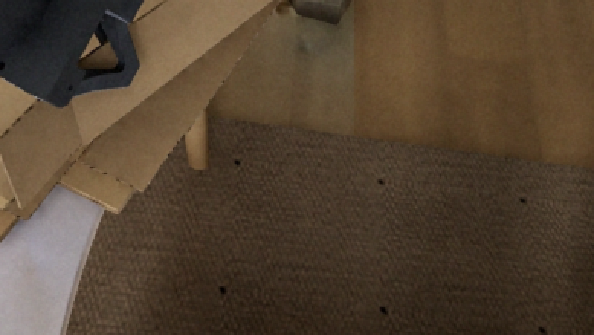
The estimated distance from the brown cardboard blank @ 107,191 to point 243,45 is 160 millimeters.
The distance from the camera to the brown cardboard blank @ 107,191 is 473 millimeters.
From the viewpoint of this photo, point 37,16 is 317 millimeters away.
Measured from the camera, point 5,101 is 443 millimeters away.
Seen from the camera, point 78,164 lies at a depth of 482 millimeters.
The real-world distance between point 86,147 and point 78,164 is approximately 13 millimeters.
From the camera's viewpoint, the farther of point 243,45 and point 86,147 is point 243,45.
Seen from the camera, point 184,9 lies at a depth of 438 millimeters.
